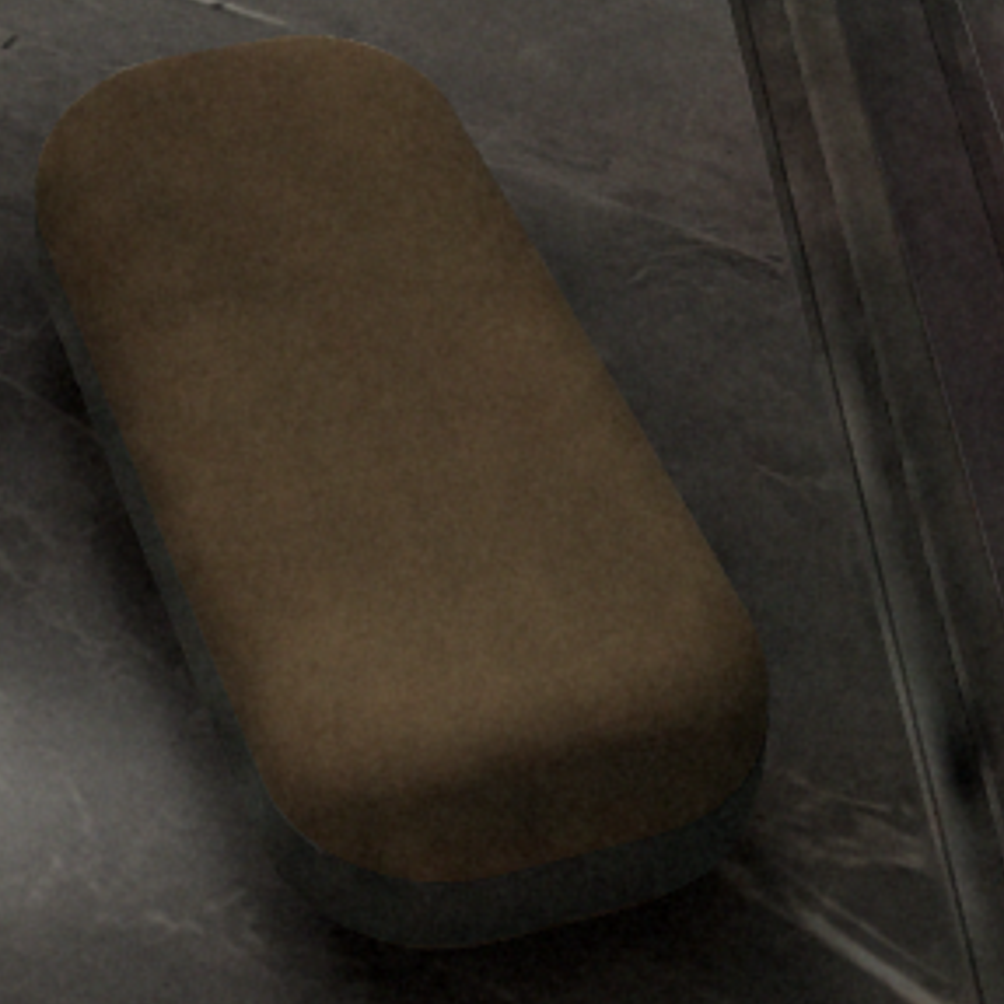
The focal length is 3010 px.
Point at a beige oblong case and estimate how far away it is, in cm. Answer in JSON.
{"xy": [432, 645], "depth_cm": 41.6}
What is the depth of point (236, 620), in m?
0.431
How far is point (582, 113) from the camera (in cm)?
57.9
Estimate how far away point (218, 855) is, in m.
0.447
